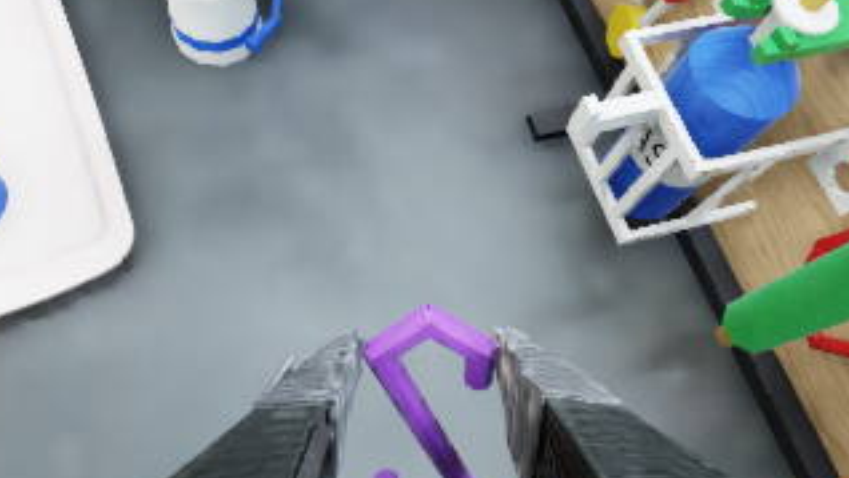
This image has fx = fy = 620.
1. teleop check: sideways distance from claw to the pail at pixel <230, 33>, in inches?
left by 3.8 inches
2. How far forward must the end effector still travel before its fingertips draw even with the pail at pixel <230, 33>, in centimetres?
26.0 centimetres
